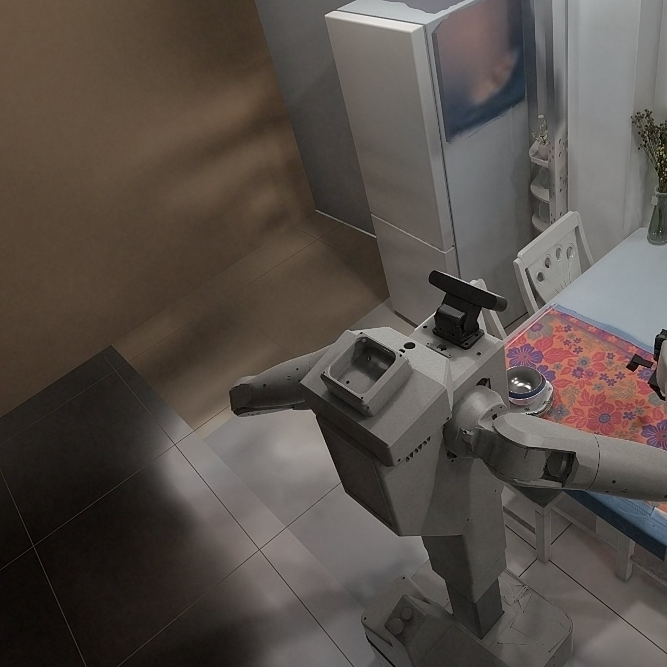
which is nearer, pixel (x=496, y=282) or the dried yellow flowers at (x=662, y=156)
The dried yellow flowers at (x=662, y=156)
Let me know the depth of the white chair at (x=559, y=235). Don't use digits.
Two hundred forty-five centimetres
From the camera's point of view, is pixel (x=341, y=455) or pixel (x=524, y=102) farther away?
Pixel (x=524, y=102)
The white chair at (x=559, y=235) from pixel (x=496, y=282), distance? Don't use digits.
Seventy-two centimetres
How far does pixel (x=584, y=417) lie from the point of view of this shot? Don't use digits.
One hundred ninety-seven centimetres
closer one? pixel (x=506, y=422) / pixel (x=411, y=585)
Pixel (x=506, y=422)
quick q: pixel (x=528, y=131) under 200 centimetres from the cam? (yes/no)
No
